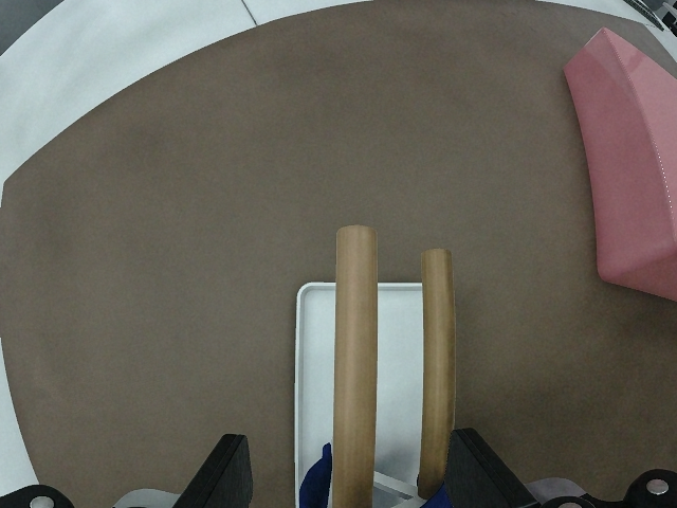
Prompt: I want the depth gap: how far behind the point at 384,225 is the point at 435,22?
(A) 4 cm
(B) 2 cm
(C) 8 cm
(D) 16 cm
Response: (C) 8 cm

Prompt: Give me the depth of the point at 96,425.
(A) 21 cm
(B) 35 cm
Response: (A) 21 cm

Prompt: Please verify whether the lens is less than 60 cm from the point at 390,146.
(A) Yes
(B) No
Response: (A) Yes

Prompt: Please verify whether the lens is less than 52 cm from the point at 224,100.
(A) No
(B) Yes
Response: (B) Yes

